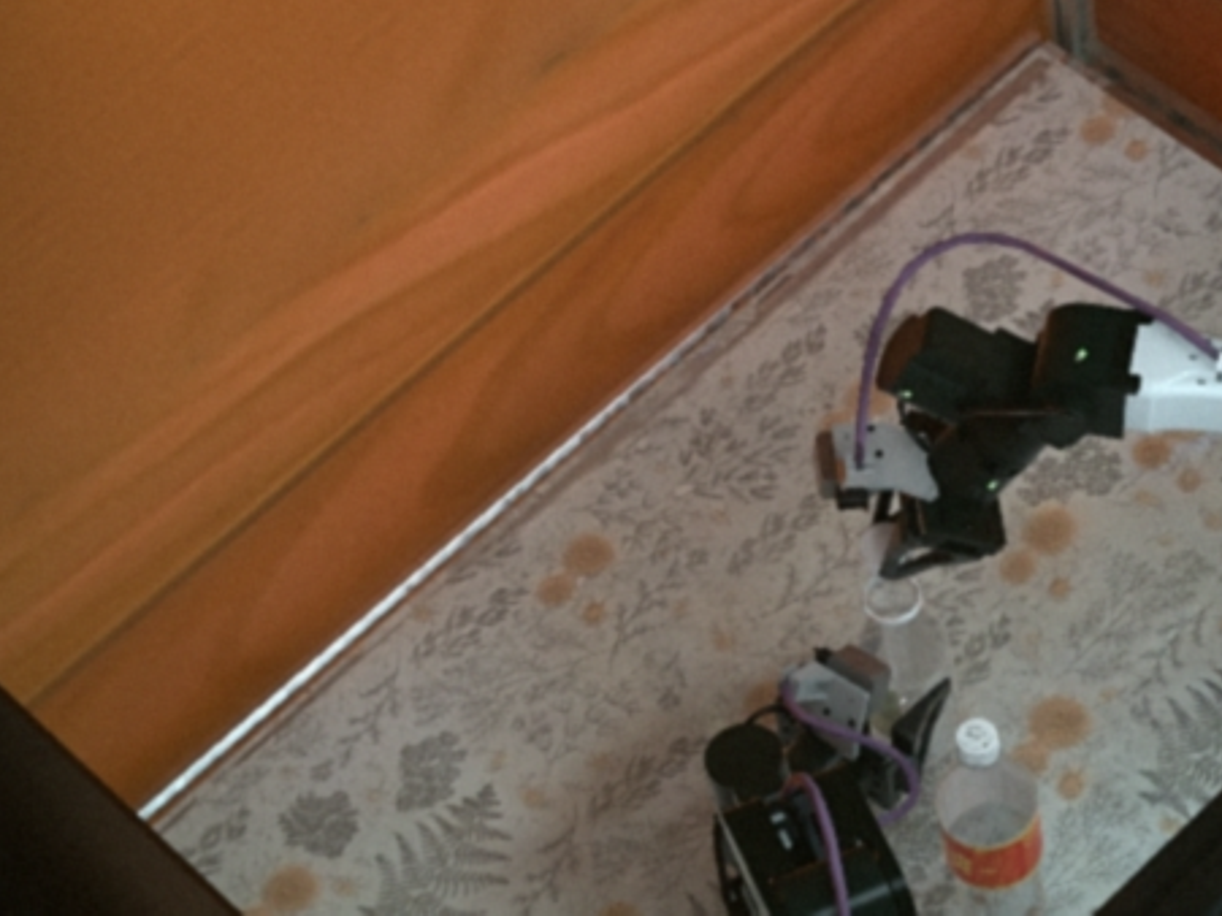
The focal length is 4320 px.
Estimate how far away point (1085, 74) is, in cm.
358.9
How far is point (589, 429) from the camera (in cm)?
346.1
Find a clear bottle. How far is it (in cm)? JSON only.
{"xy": [1001, 830], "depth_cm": 297.2}
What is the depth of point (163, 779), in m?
3.32
